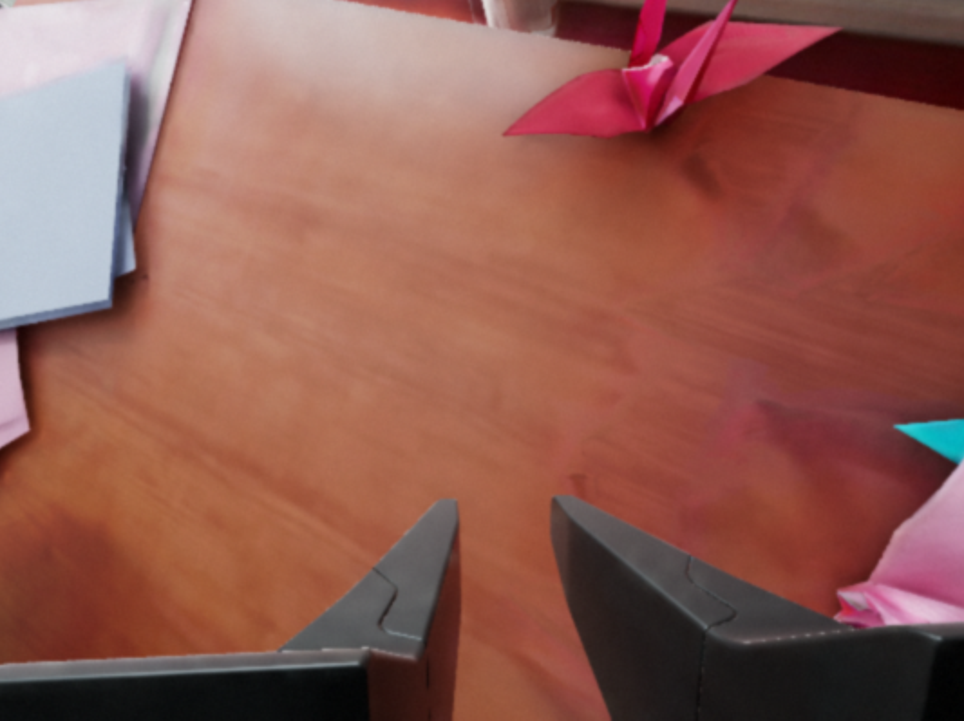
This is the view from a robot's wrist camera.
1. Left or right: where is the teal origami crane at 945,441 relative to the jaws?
right
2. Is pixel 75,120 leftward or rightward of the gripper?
left
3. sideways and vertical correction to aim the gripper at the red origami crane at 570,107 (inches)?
right by 1.6; up by 4.7
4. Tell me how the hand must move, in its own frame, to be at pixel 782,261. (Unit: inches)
right by 4.7; up by 2.2; forward by 3.6
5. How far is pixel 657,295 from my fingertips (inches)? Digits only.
5.2
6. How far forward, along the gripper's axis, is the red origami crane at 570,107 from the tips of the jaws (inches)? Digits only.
4.7
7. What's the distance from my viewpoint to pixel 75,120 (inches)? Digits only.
11.2
